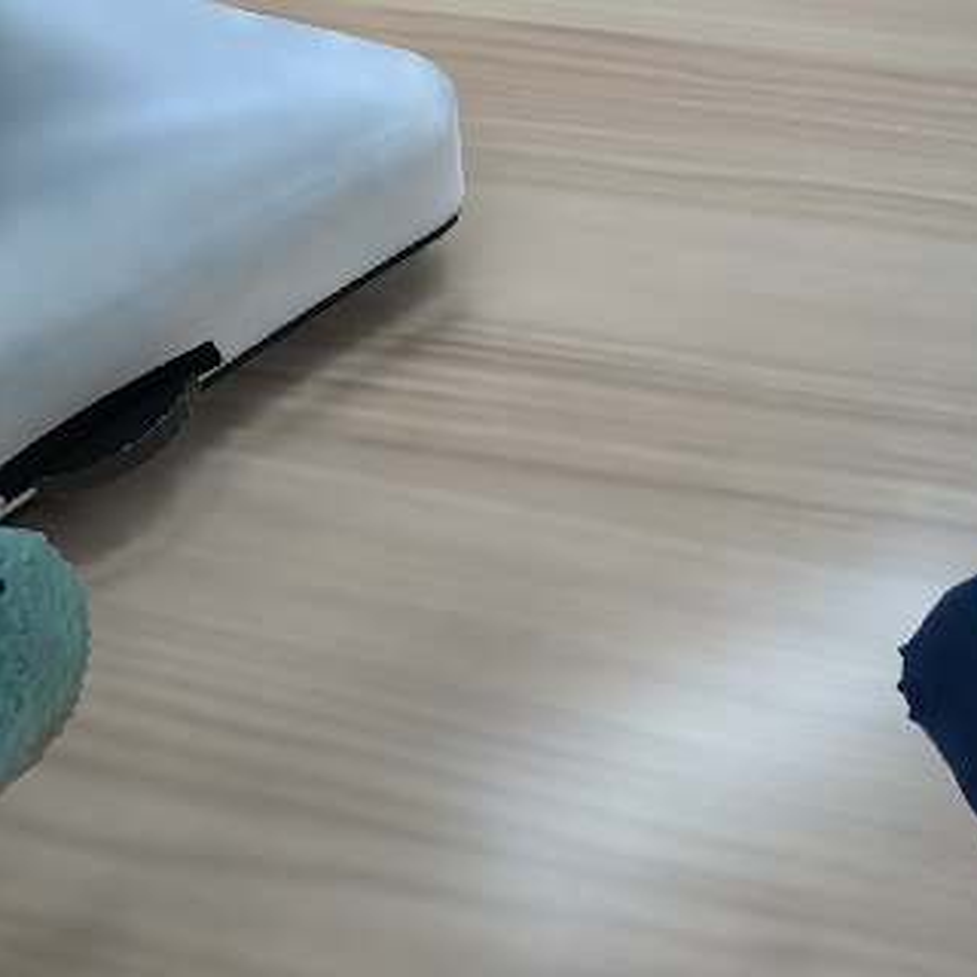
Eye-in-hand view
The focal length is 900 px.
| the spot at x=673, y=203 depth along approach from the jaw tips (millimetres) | 140 |
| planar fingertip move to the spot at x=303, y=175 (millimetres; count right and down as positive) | -31, -49 |
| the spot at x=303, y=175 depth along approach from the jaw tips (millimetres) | 82 |
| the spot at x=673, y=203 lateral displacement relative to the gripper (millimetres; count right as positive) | 46 |
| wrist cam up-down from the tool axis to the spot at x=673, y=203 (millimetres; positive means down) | -48 |
